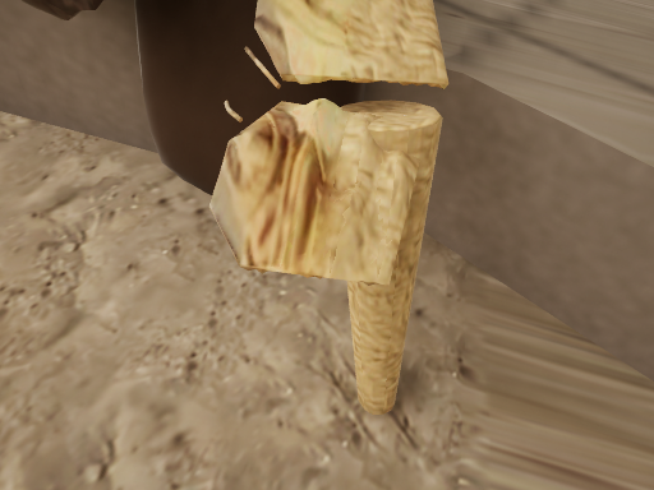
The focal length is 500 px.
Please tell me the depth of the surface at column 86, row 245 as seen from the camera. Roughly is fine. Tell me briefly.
About 59 cm from the camera.
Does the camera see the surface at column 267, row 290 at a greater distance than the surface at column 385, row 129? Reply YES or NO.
YES
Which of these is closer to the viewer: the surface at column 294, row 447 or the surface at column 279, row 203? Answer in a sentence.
It looks like the surface at column 279, row 203 is nearer.
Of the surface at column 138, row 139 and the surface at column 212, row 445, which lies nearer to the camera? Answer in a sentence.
That would be the surface at column 212, row 445.
